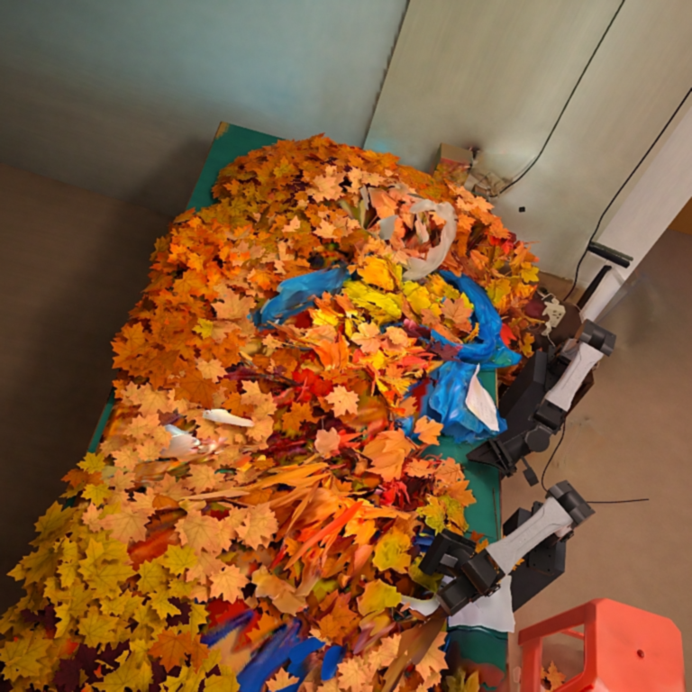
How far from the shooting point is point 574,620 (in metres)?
2.17

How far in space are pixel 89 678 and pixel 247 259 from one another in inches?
46.51

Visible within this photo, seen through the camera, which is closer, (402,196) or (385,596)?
(385,596)

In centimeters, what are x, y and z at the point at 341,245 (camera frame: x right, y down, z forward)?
(-1.3, -31.3, 221.0)

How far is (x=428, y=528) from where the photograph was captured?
174.0 centimetres

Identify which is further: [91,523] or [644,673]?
[644,673]

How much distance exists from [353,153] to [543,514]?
157.3cm

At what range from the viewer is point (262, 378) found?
6.224 feet

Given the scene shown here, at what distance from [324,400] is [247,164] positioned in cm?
100.0

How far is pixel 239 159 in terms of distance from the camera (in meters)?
2.46

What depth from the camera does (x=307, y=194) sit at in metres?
2.31

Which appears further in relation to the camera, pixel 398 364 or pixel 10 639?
pixel 398 364

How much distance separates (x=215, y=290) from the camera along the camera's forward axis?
80.06 inches

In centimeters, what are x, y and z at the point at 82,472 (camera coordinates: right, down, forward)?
(-61.3, 29.4, 165.0)

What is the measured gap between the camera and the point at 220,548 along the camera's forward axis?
1.56 meters

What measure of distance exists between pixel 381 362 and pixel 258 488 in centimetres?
54.9

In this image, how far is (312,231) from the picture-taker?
2.24m
